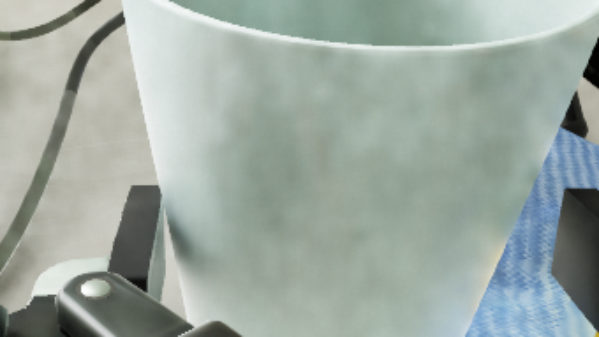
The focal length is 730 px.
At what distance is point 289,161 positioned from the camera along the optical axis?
0.368ft

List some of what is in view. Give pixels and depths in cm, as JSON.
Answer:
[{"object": "cup", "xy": [351, 37], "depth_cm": 18.6}]

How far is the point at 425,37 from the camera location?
17.9cm

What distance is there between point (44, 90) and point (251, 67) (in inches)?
10.30

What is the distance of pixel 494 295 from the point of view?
243 mm

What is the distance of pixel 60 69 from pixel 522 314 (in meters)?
0.24

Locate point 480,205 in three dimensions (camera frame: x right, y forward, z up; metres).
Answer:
(0.029, 0.124, -0.006)

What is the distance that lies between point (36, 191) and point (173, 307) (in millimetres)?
60

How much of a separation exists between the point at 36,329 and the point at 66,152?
0.20 meters

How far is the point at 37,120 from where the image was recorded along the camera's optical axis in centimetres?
31.6

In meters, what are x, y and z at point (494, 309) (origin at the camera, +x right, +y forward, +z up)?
(0.059, 0.238, -0.042)

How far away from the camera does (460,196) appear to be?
119 mm

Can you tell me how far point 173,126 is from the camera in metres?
0.12

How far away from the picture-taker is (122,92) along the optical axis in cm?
34.1

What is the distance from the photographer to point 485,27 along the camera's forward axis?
16.7 cm
